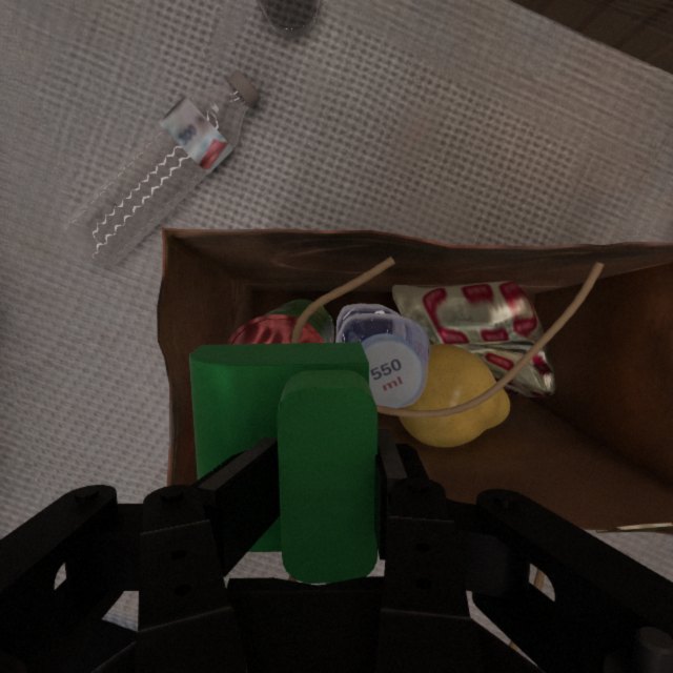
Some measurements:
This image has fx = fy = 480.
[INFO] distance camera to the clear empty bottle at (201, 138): 16.0 in
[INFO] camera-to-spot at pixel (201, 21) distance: 17.3 in
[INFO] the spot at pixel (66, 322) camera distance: 18.8 in
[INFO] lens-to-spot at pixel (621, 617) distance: 3.0 in
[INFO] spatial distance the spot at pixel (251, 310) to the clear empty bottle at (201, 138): 6.2 in
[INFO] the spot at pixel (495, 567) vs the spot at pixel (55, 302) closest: the spot at pixel (495, 567)
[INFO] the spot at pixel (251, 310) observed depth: 18.3 in
